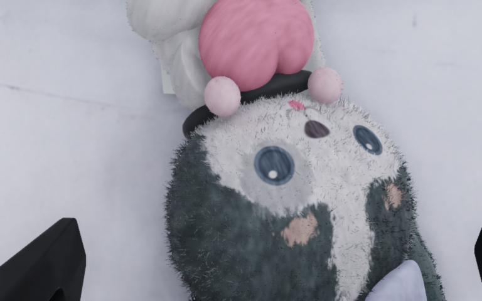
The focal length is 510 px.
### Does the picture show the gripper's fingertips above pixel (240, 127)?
no

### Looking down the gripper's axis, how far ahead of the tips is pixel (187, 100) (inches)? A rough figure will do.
1

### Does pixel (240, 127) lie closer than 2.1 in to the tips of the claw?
yes

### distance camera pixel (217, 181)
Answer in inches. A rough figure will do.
4

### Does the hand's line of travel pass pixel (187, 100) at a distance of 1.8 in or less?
yes

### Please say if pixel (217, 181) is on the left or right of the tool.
left

